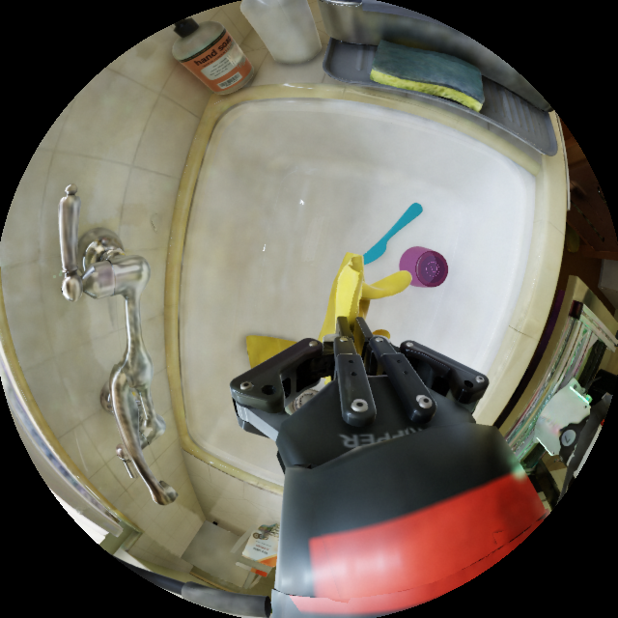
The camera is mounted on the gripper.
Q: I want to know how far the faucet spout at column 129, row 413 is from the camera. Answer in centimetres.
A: About 14.2 cm.
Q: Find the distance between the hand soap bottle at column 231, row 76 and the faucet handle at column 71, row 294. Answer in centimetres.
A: ~32.1 cm
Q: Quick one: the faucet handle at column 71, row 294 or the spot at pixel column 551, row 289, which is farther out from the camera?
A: The spot at pixel column 551, row 289, it's more distant.
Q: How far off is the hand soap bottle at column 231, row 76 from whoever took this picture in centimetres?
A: Depth: 16.0 cm.
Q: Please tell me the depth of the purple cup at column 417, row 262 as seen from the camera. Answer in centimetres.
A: Its depth is about 29.3 cm.
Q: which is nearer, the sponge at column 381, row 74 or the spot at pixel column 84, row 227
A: That would be the sponge at column 381, row 74.
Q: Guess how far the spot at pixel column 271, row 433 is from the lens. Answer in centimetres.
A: The camera is 7.5 cm from the spot at pixel column 271, row 433.
